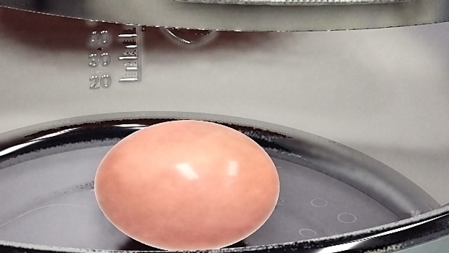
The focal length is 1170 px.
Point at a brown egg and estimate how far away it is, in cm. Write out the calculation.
Location: (144, 182)
Edges: (94, 185), (279, 185)
Size in the image = 279 - 94 = 185 px
Physical size ≈ 5.8 cm
Depth = focal length * physical size / size in the image = 1170 * 5.8 / 185 = 36.7 cm
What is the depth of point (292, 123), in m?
0.432
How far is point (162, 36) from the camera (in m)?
0.427
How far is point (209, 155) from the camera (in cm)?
35.5
